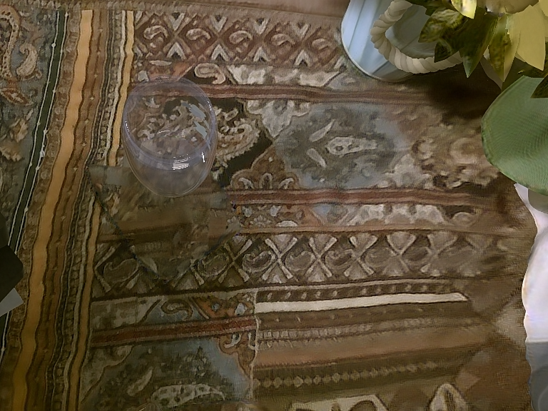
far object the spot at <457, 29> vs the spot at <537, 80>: the spot at <537, 80>
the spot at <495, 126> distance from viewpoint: 312 mm
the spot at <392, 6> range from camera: 332 mm
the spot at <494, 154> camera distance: 315 mm
